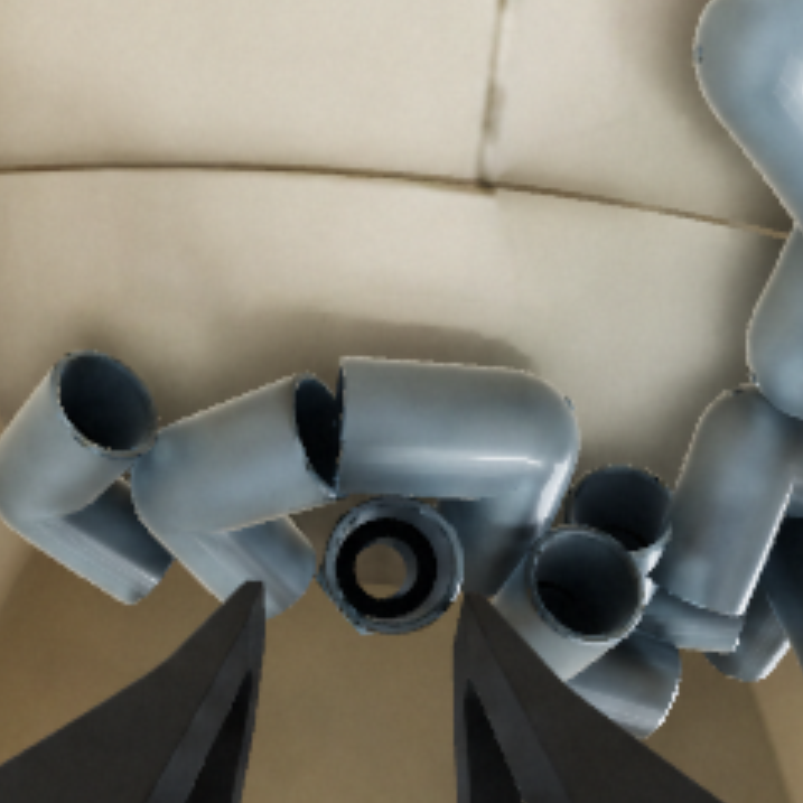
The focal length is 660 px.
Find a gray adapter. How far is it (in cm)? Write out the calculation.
Position in the image: (421, 599)
Edges: (341, 514), (441, 614)
Span in the image = √((441 − 341)² + (614 − 514)²) = 141 px
True span ≈ 2.6 cm
Distance from the camera = focal length × true span / span in the image = 660 × 2.6 / 141 = 12.2 cm
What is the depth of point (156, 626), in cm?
15.6
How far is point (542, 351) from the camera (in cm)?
12.7
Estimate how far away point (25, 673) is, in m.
0.140
